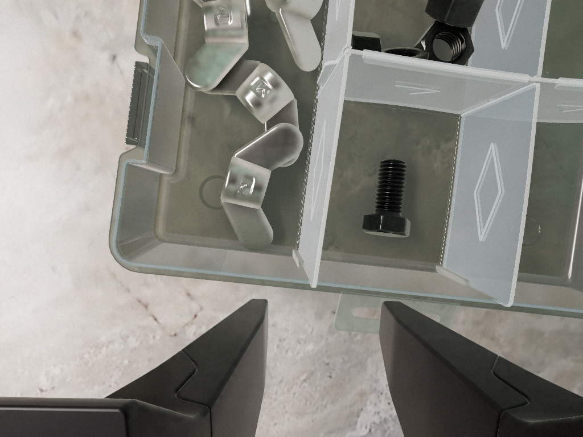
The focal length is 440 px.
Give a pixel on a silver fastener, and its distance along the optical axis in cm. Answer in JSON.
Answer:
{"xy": [251, 233], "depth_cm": 18.3}

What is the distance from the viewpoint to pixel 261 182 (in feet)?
0.56

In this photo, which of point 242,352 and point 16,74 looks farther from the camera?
point 16,74

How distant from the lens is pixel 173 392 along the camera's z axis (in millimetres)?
60

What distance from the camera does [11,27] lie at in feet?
0.59

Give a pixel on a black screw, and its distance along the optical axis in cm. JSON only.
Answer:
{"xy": [393, 169], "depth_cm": 18.1}

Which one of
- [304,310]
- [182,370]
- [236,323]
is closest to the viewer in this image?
[182,370]

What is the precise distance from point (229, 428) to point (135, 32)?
0.17 metres

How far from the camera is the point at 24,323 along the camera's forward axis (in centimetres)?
18.6

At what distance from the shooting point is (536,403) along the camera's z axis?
0.192 ft

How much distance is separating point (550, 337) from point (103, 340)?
203 mm

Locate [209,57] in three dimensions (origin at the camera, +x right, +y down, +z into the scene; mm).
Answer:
(-32, -62, 169)

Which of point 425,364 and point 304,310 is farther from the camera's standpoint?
point 304,310

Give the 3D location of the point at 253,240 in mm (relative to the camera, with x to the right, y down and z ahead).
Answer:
(-16, 9, 184)

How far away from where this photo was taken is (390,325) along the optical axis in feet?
0.32

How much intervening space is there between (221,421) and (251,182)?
116 millimetres

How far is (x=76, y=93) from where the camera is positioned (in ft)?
0.60

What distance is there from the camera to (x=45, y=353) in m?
0.19

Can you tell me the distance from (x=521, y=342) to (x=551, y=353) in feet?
0.05
